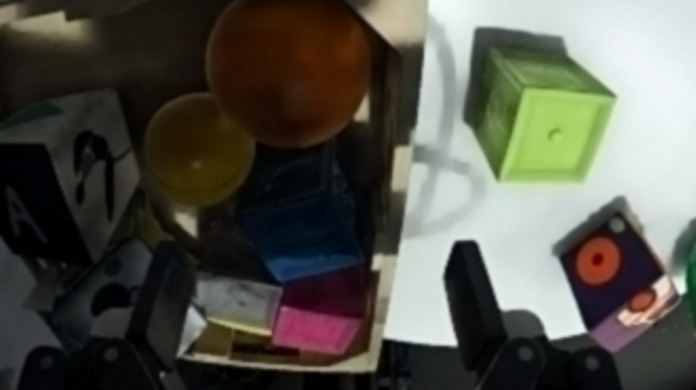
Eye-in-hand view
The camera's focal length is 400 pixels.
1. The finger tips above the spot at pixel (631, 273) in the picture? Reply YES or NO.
YES
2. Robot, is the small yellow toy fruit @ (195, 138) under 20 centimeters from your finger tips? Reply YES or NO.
YES
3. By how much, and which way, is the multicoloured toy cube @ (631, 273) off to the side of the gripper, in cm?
right 22.2
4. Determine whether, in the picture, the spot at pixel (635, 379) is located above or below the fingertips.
below
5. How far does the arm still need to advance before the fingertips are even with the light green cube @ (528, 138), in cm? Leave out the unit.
5.4
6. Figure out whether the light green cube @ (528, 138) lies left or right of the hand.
right
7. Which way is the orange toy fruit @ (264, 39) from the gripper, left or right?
left
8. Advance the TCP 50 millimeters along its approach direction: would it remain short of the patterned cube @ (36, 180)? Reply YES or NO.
NO
